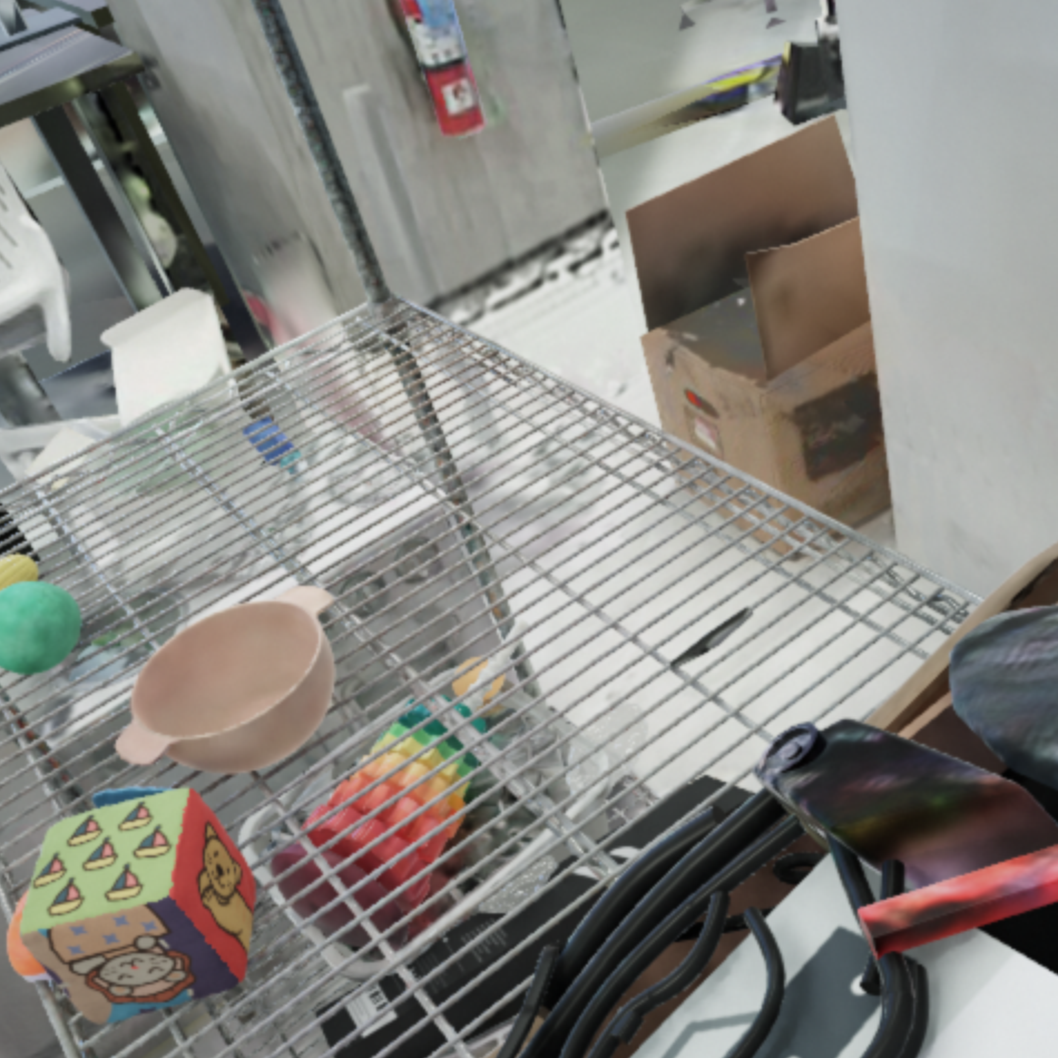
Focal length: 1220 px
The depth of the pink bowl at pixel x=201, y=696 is 78 cm.
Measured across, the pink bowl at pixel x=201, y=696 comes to 12 cm.
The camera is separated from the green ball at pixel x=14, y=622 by 83 cm.
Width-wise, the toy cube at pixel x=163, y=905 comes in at 11 cm.
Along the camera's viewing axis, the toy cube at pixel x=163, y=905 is 58 cm out.
